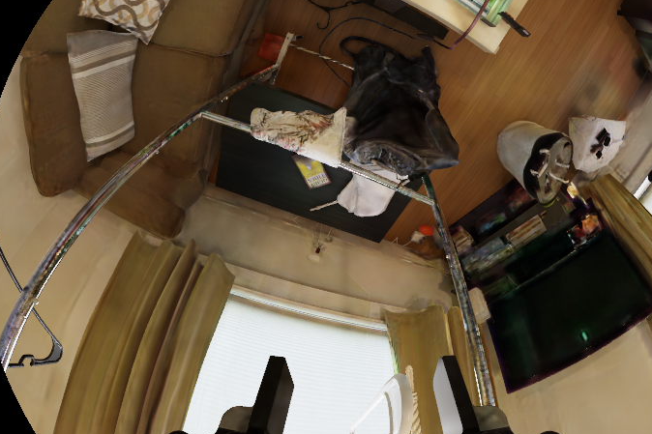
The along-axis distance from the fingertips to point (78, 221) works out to 13 cm.
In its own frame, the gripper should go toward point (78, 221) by 40 cm left and 2 cm up.
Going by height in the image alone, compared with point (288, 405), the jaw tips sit higher.
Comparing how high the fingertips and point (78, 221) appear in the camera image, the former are lower.
